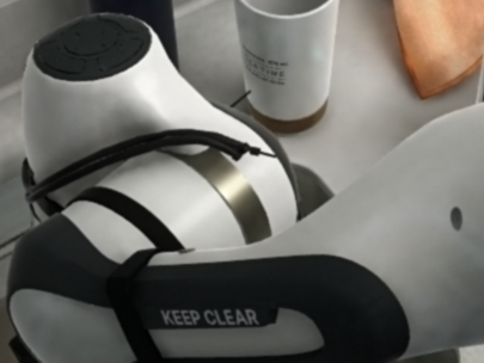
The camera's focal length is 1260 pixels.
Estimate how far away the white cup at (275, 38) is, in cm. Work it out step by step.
Actual span ≈ 8.0 cm
Edge pixels: (239, 38), (334, 38)
Apparent span = 334 - 239 = 95 px
Depth = focal length × actual span / apparent span = 1260 × 8.0 / 95 = 106.1 cm
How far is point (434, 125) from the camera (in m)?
0.573
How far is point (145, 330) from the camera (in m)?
0.616
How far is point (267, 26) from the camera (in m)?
1.016
